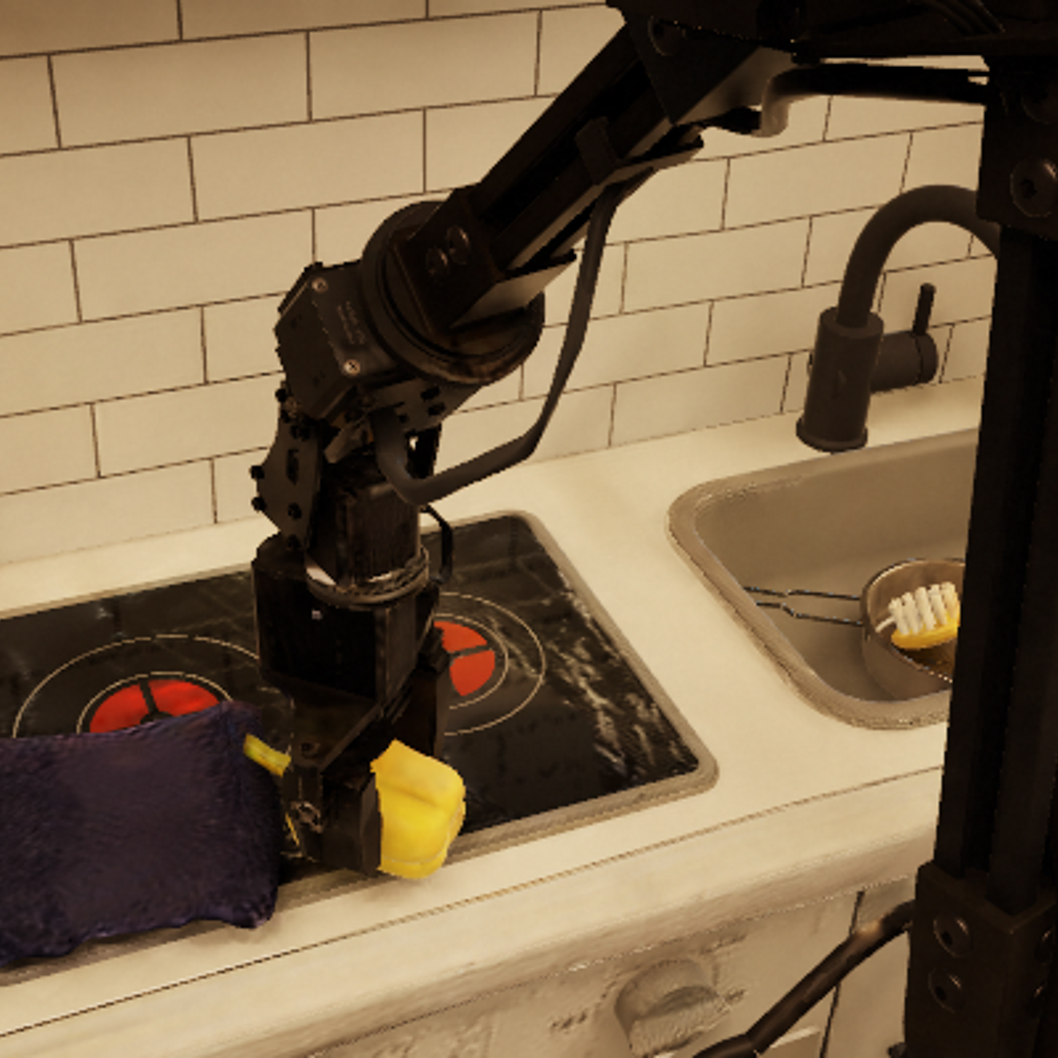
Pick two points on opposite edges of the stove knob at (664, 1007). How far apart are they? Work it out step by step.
Real size ≈ 3.7 cm
Edge pixels: (624, 1034), (708, 979)
Size in the image = √((708 - 624)² + (1034 - 979)²) = 100 px
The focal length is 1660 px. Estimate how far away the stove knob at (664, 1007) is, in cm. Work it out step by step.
Depth = focal length × real size / size in the image = 1660 × 3.7 / 100 = 61.4 cm
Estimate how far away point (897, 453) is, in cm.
82.6
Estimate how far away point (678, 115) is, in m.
0.307
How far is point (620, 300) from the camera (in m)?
0.779
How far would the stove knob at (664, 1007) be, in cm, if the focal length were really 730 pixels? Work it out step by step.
Depth = focal length × real size / size in the image = 730 × 3.7 / 100 = 27.0 cm
